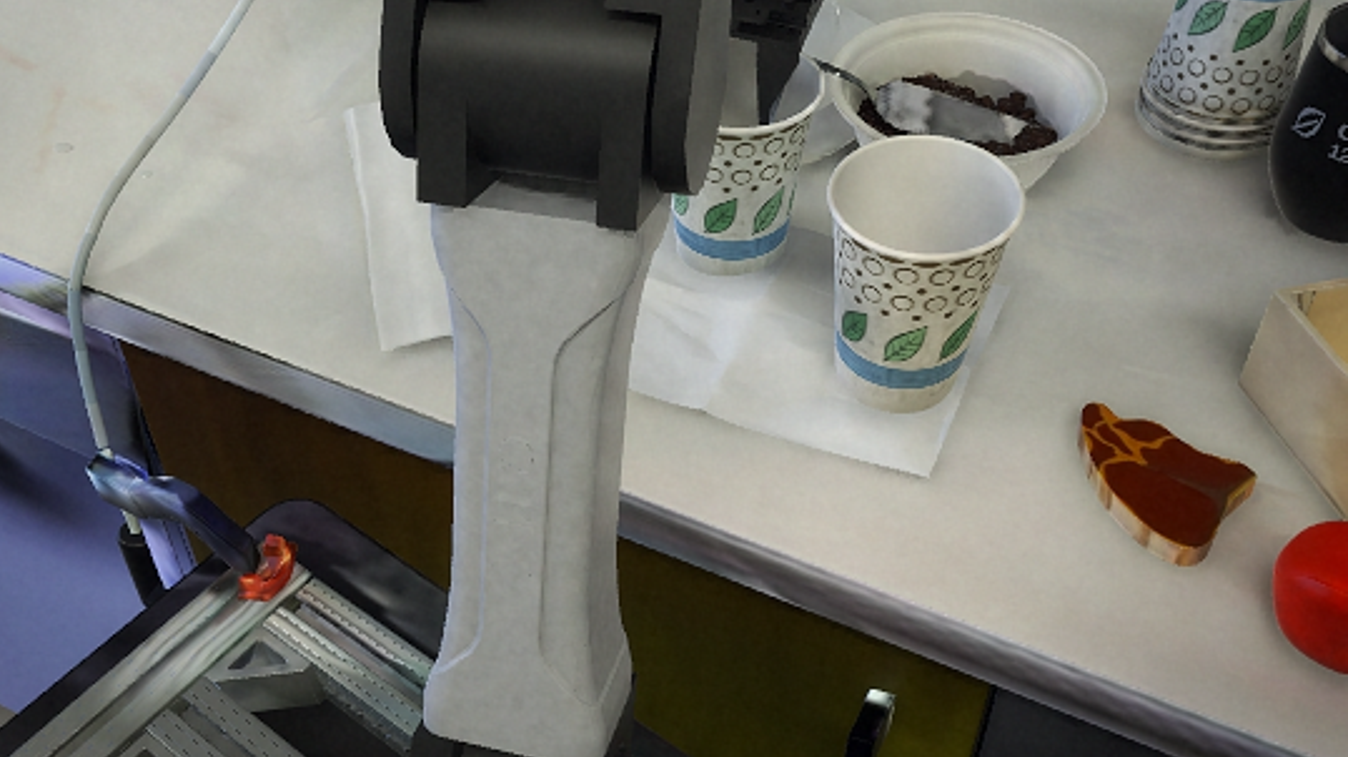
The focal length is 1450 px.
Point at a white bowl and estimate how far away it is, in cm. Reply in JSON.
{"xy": [978, 38], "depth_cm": 88.8}
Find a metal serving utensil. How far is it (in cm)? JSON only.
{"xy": [968, 121], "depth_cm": 86.0}
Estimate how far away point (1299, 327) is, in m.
0.674
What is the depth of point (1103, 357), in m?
0.754
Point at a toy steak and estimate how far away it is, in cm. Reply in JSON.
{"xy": [1168, 472], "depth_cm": 67.8}
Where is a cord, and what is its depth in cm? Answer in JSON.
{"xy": [129, 166], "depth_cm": 84.7}
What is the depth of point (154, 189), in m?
0.905
